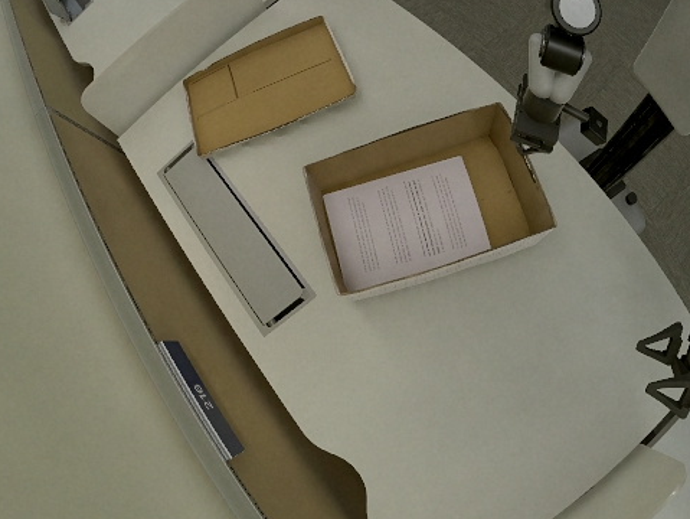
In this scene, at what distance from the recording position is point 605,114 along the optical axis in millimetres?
1510

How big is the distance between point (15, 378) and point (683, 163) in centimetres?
222.0

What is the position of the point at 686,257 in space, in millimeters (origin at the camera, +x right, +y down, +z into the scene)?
(1434, 7, 1361)

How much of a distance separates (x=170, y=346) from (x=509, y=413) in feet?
2.069

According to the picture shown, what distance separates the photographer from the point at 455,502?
2.377ft

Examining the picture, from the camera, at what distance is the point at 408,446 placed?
76.2cm

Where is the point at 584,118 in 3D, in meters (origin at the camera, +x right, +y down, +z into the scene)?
(0.347, -0.189, 0.511)

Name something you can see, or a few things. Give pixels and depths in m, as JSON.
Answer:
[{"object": "cardboard box lid", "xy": [278, 95], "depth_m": 0.925}, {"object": "grey metal grommet cover", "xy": [239, 258], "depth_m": 0.882}]

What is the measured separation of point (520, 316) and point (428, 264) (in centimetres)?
21.0

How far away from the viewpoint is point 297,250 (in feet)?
2.837

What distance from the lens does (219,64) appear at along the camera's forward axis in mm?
961

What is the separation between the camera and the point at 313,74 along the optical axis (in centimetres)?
91.9

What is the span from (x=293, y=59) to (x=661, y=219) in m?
1.548

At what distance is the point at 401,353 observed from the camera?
2.610 ft

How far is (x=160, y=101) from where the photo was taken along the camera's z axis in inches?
39.36

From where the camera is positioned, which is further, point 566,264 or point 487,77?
point 487,77
